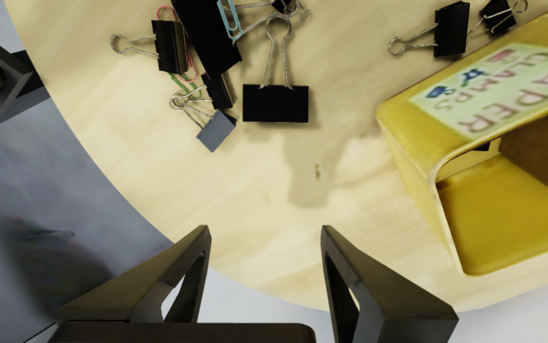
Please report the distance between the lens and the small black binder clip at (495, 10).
7.3 in
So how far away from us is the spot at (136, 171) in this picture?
9.9 in
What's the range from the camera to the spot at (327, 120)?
9.2 in
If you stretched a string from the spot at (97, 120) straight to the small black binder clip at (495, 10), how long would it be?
12.2 in
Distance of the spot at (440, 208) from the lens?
6.4 in
